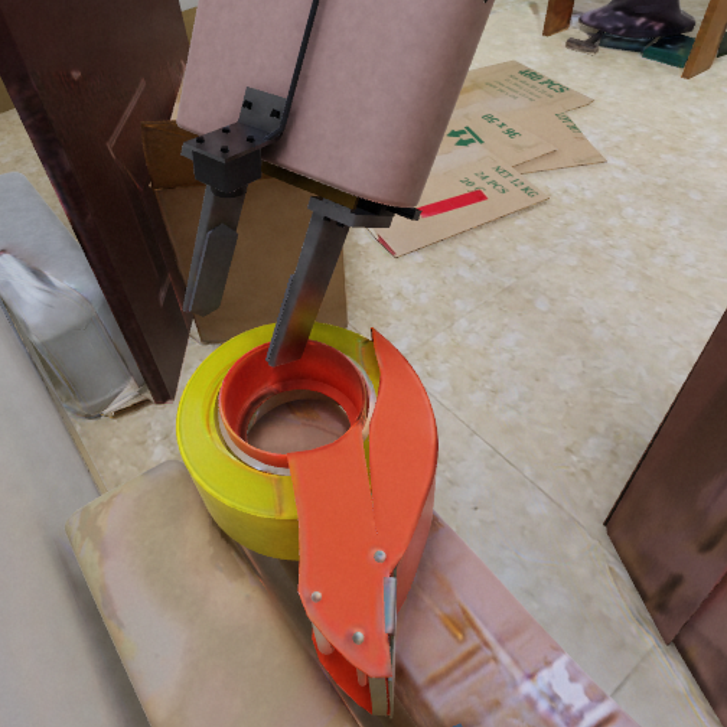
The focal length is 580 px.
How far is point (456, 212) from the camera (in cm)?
153.5
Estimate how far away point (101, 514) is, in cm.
33.6
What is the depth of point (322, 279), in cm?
30.1
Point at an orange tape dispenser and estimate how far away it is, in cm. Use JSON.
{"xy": [338, 512], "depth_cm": 26.0}
